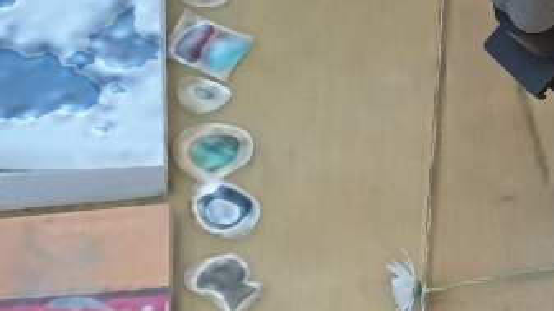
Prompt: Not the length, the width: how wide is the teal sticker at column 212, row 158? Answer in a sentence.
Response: The width across the teal sticker at column 212, row 158 works out to 0.07 m.

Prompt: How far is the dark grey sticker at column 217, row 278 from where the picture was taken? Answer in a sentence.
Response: The dark grey sticker at column 217, row 278 lies at roughly 2.03 m from the camera.

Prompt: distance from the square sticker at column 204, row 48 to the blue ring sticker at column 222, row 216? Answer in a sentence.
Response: Between the square sticker at column 204, row 48 and the blue ring sticker at column 222, row 216, the distance is 0.20 m.

